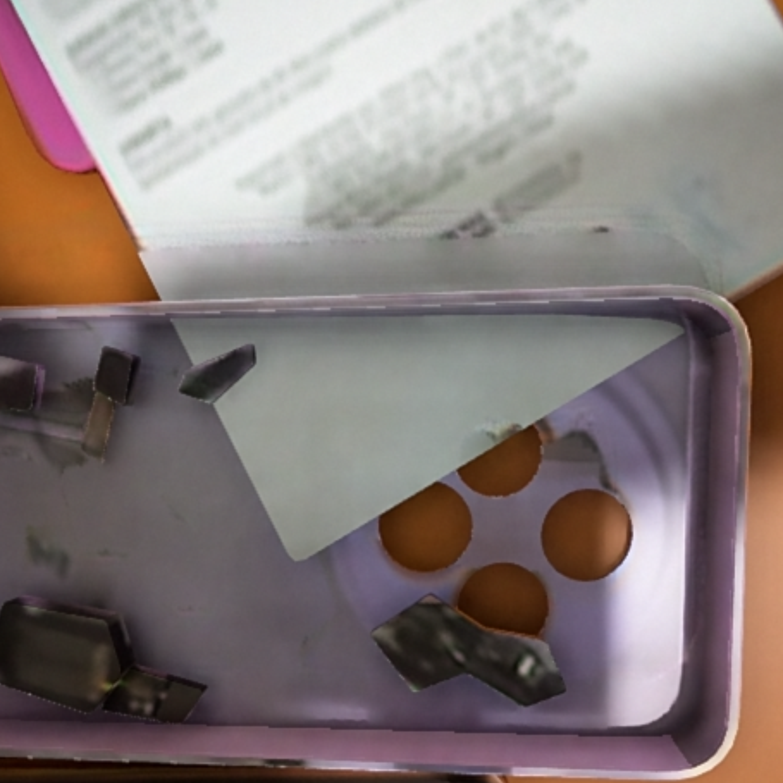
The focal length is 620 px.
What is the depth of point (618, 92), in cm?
11.4
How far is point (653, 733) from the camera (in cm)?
11.7
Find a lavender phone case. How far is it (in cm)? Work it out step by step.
Pixel: (229, 628)
Edge pixels: (266, 765), (274, 298)
Apparent size = √((274 − 266)² + (765 − 298)²) = 467 px
True size ≈ 8.8 cm
Distance = focal length × true size ÷ apparent size = 620 × 8.8 ÷ 467 = 11.7 cm
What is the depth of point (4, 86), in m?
0.128
